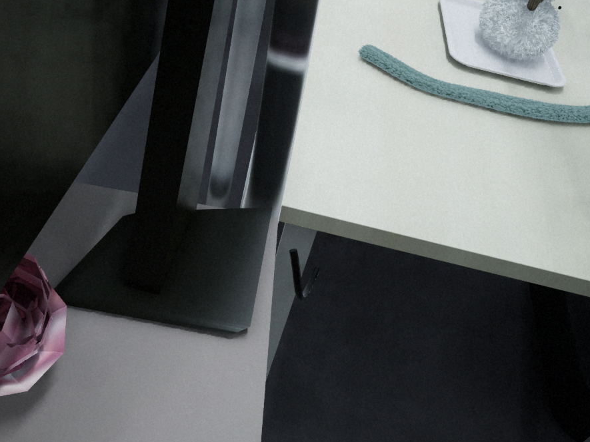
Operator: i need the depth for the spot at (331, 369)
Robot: ~140.3 centimetres
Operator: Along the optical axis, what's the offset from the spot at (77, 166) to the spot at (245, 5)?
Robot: ~16.6 centimetres
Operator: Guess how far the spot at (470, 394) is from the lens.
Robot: ~143.5 centimetres
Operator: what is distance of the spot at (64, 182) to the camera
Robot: ~33.7 centimetres
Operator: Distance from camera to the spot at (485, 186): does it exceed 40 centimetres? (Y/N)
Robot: Y
